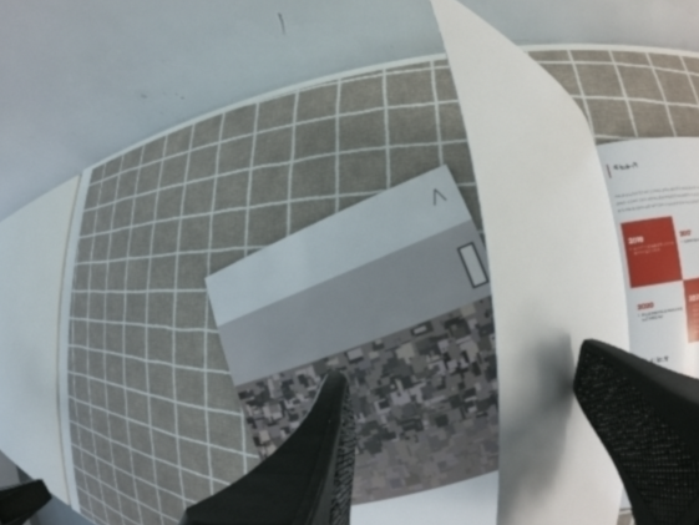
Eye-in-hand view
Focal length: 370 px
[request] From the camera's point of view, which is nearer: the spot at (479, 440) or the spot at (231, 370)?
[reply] the spot at (479, 440)
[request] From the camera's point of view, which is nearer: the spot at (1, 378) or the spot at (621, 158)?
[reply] the spot at (621, 158)
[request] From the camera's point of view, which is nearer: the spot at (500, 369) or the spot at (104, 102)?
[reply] the spot at (500, 369)
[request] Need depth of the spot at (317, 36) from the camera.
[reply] 10.8 inches
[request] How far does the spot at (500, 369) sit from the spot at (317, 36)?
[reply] 11.7 inches
